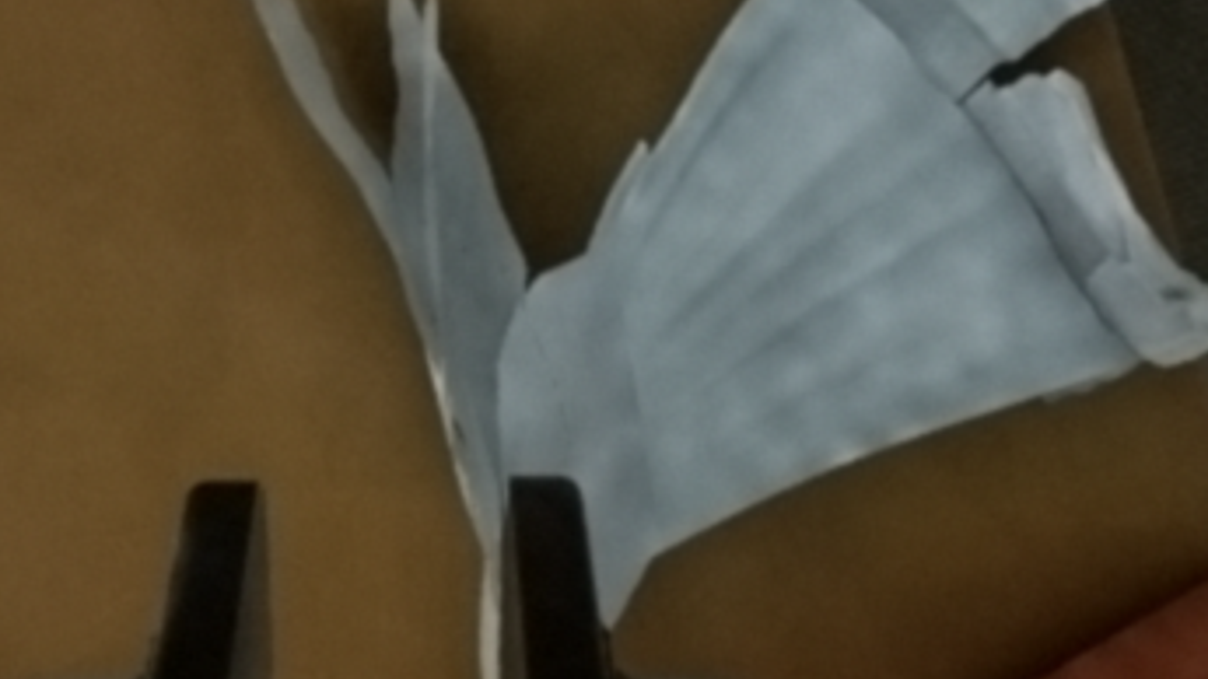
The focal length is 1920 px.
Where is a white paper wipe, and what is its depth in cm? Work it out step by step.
Pixel: (835, 131)
Endpoints: (441, 412), (1137, 211)
Span in pixels = sqrt((1137 - 441)**2 + (412 - 211)**2) = 724 px
Actual span ~ 8.4 cm
Depth = focal length * actual span / span in pixels = 1920 * 8.4 / 724 = 22.3 cm
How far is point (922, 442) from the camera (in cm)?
27.2
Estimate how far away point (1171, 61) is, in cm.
100.8
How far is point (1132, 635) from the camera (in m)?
0.279
